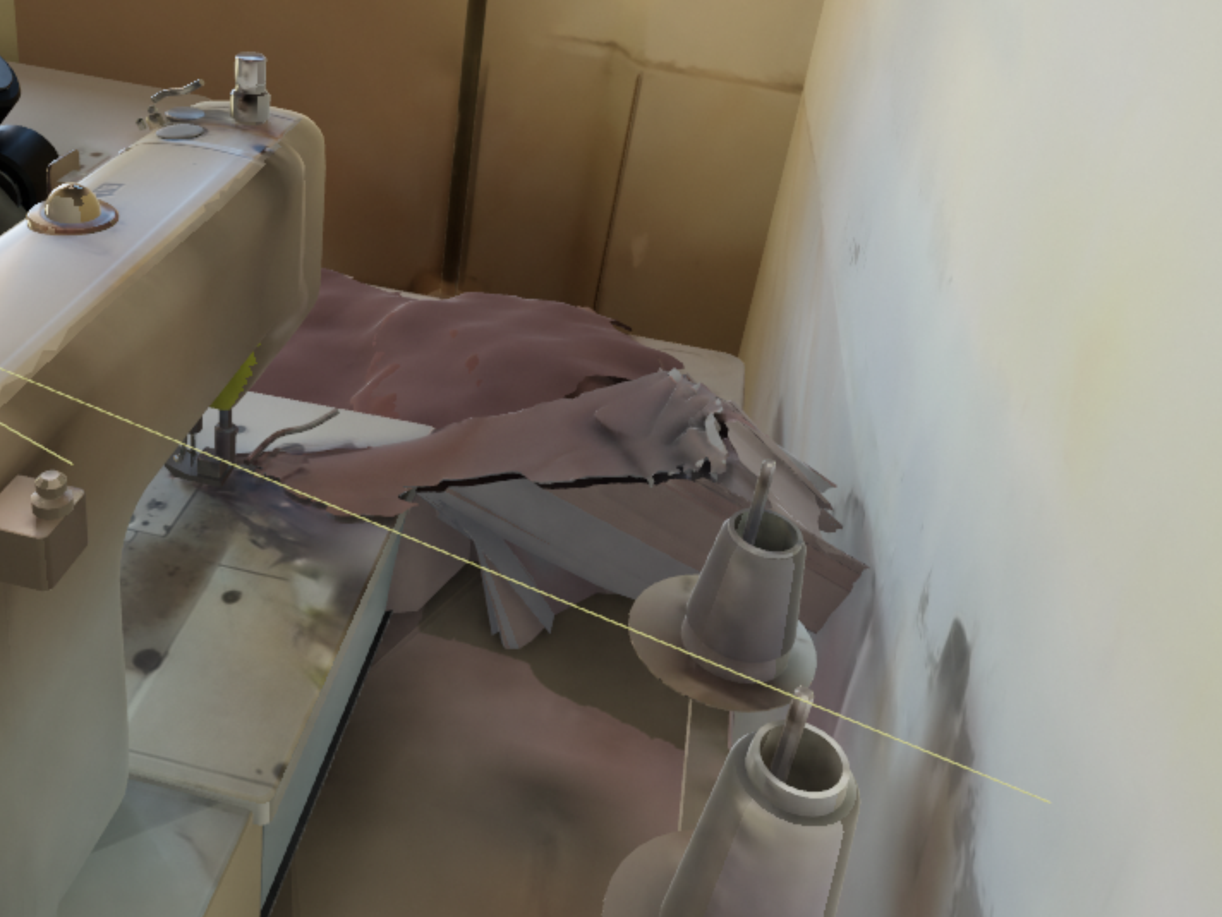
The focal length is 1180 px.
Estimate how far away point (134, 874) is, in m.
0.498
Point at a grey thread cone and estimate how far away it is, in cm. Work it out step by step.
Pixel: (762, 830)
Endpoints: (691, 837), (845, 873)
Size in pixels = √((845 − 691)² + (873 − 837)²) = 158 px
Physical size ≈ 4.6 cm
Distance from the camera = focal length × physical size / size in pixels = 1180 × 4.6 / 158 = 34.4 cm
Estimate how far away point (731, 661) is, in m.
0.499
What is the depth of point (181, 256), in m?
0.486
